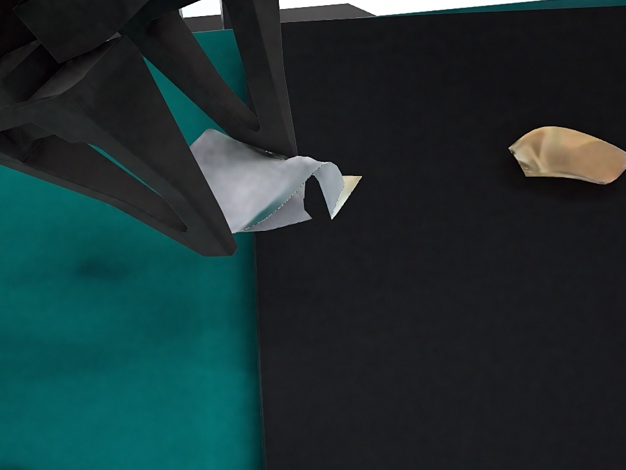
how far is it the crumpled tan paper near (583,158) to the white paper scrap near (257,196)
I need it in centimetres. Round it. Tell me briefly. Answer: About 14 centimetres apart.
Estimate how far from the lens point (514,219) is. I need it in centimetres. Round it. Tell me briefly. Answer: Estimated at 26 centimetres.
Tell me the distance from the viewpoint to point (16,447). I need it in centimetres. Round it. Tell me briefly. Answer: 22 centimetres or so.
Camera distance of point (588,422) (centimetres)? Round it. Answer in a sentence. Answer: That's 21 centimetres.
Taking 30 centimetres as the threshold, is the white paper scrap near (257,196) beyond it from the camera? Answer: no
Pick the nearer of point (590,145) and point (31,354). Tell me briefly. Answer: Point (31,354), it seems.
